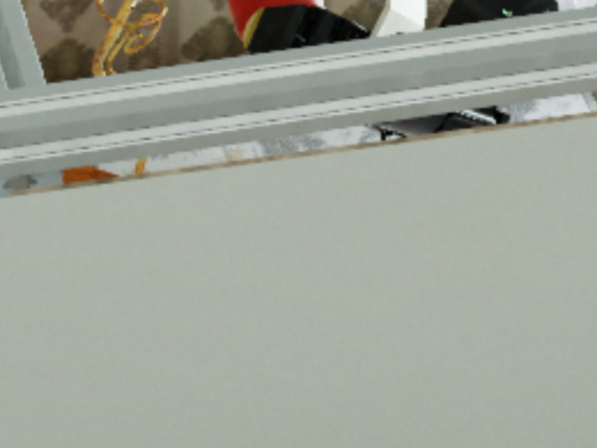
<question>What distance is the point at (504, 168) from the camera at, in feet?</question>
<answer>5.7</answer>
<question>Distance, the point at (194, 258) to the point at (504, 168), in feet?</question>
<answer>0.5</answer>
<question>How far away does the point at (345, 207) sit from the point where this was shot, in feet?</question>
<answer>5.7</answer>
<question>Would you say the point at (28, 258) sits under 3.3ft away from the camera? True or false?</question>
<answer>False</answer>
